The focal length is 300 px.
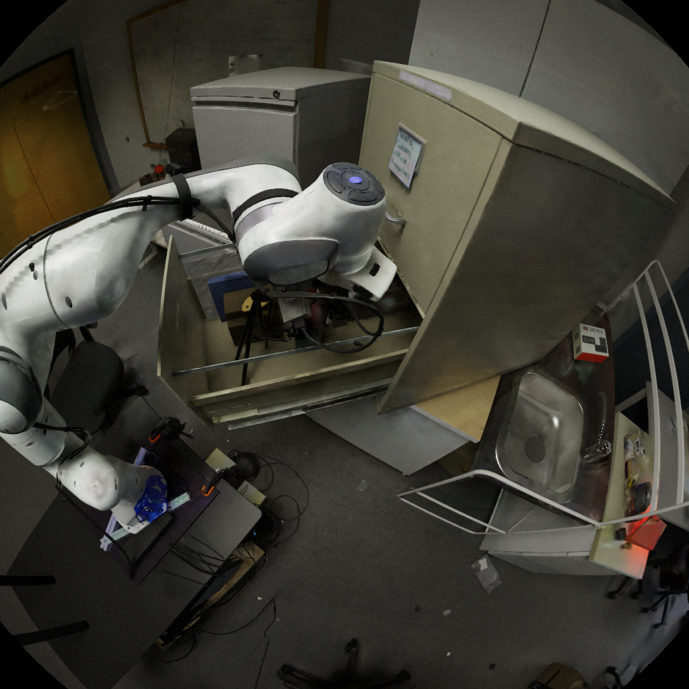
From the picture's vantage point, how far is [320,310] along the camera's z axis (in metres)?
0.701

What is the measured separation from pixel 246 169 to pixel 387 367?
0.478 m

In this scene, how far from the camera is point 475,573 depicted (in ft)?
4.222

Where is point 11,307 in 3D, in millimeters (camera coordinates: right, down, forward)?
(-328, -37, 168)

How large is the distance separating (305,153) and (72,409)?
1612 mm

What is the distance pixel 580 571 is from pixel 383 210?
5.366 feet

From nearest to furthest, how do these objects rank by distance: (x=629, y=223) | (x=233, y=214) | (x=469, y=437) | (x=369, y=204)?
(x=369, y=204)
(x=233, y=214)
(x=629, y=223)
(x=469, y=437)

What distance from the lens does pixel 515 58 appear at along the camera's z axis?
51.5 centimetres

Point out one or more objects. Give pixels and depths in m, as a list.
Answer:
- small black tripod (257, 298): 0.570 m

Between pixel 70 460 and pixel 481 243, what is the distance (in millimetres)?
775

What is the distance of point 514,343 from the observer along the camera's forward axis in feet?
2.363

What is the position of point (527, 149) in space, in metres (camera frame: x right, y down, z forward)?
(0.190, -0.203, 0.230)

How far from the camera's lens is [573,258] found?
44.5 cm

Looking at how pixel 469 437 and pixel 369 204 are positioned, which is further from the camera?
pixel 469 437

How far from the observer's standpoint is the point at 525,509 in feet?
4.034

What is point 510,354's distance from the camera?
2.608ft

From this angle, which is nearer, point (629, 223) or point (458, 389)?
point (629, 223)

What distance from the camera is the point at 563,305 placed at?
621 millimetres
